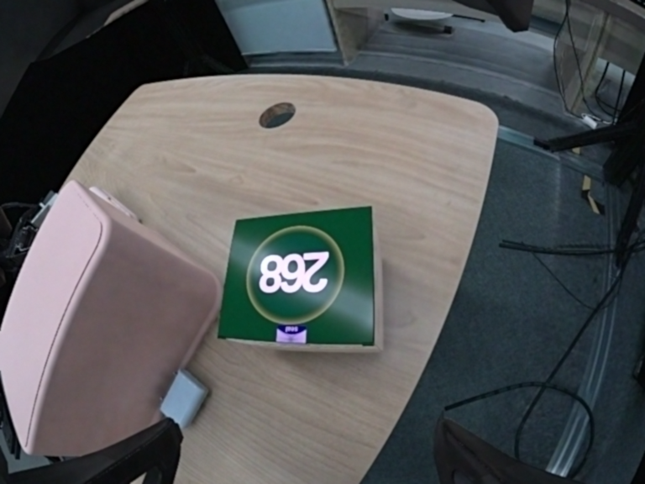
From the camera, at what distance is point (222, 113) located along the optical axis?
1.195ft

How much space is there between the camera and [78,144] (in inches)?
44.51

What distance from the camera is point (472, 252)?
0.78 meters

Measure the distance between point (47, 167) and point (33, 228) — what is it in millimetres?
1321

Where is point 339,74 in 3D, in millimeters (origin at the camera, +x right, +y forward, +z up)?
(89, 1308, 867)

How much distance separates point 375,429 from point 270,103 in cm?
37.1

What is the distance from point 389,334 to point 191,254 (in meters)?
0.20

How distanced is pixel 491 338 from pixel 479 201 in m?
0.64

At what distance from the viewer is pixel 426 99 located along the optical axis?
277 mm

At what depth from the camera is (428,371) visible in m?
0.68

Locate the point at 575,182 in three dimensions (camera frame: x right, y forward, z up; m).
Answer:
(0.941, 0.756, 0.220)

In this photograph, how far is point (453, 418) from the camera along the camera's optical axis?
60.4 centimetres

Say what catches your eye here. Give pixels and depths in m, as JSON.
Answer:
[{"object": "square box", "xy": [281, 260], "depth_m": 0.151}]

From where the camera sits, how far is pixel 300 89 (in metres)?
0.34

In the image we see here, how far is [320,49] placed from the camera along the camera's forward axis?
1.25 meters

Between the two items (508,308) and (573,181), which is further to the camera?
(573,181)

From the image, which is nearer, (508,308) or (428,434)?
(428,434)

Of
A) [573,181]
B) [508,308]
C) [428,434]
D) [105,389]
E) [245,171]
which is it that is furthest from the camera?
[573,181]
